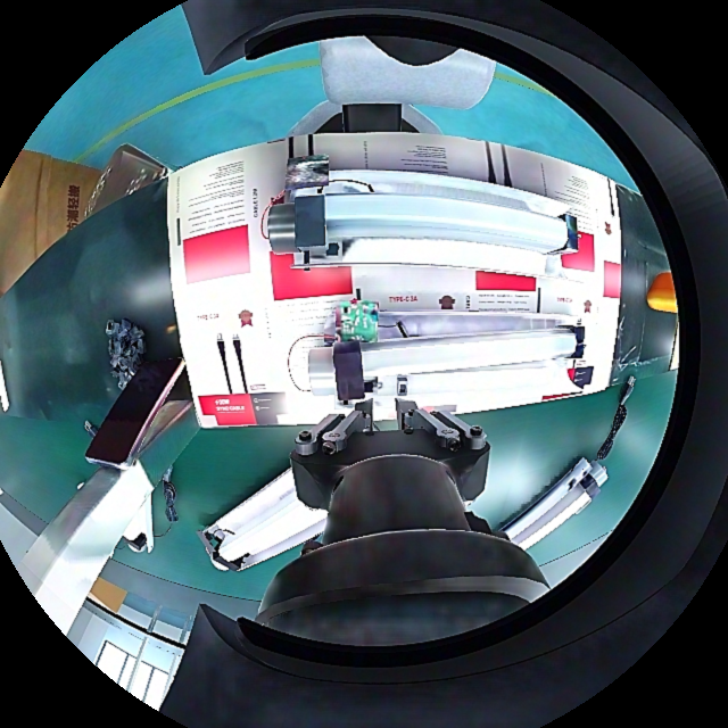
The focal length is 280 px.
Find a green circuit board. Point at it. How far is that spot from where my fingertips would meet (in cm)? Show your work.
Where the fingertips would meet: pixel (384, 400), depth ≈ 23.5 cm
Green circuit board: pixel (348, 324), depth ≈ 26.8 cm
Forward = object depth − fingertip depth = 26.8 − 23.5 = 3.3 cm
Right of the fingertips ≈ -3.2 cm
Down from the fingertips ≈ -6.9 cm
Total distance = √(forward² + right² + down²) = √(3.3² + (-3.2)² + (-6.9)²) = 8.3 cm
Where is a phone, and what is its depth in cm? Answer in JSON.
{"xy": [114, 444], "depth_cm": 19.5}
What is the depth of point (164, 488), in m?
0.379
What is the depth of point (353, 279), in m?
0.292
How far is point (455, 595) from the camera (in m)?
0.031
